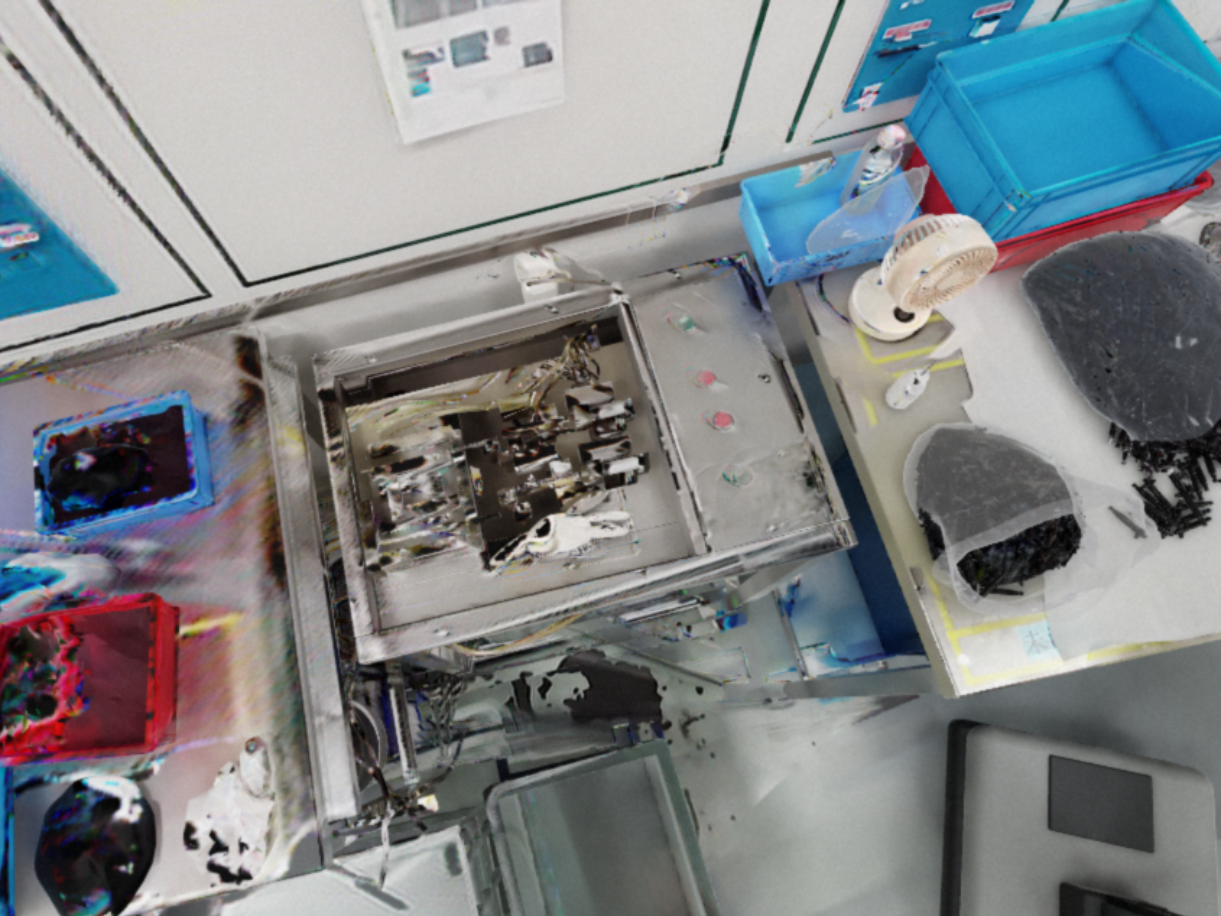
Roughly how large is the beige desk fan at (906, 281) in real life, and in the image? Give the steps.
Real size ≈ 22.1 cm
Opposite edges: (854, 322), (979, 224)
Size in the image = √((979 − 854)² + (322 − 224)²) = 159 px
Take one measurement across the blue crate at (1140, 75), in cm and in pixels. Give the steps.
Real size ≈ 27.0 cm
Opposite edges: (1052, 21), (1107, 209)
Size in the image = √((1107 − 1052)² + (209 − 21)²) = 196 px
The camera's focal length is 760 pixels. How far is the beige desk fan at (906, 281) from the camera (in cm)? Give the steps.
Distance from the camera = focal length × real size / size in the image = 760 × 22.1 / 159 = 105.6 cm
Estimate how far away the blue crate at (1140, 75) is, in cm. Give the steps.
Distance from the camera = focal length × real size / size in the image = 760 × 27.0 / 196 = 104.7 cm
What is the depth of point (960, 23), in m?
1.034
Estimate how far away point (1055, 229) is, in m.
1.080
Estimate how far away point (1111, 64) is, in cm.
115.7
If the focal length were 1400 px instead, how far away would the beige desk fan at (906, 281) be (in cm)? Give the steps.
Distance from the camera = focal length × real size / size in the image = 1400 × 22.1 / 159 = 194.6 cm
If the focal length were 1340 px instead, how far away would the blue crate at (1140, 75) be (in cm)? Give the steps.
Distance from the camera = focal length × real size / size in the image = 1340 × 27.0 / 196 = 184.6 cm
